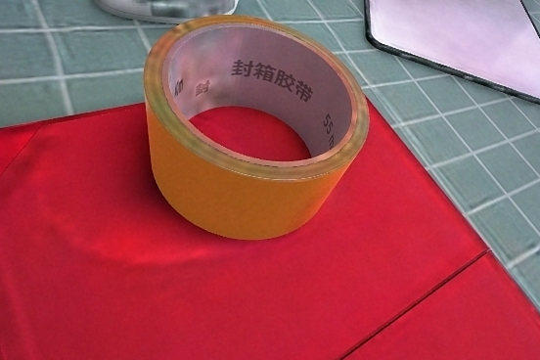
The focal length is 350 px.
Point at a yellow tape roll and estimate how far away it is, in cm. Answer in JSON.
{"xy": [289, 196], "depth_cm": 13.4}
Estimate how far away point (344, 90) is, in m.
0.162
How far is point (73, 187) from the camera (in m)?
0.152
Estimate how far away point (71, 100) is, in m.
0.179
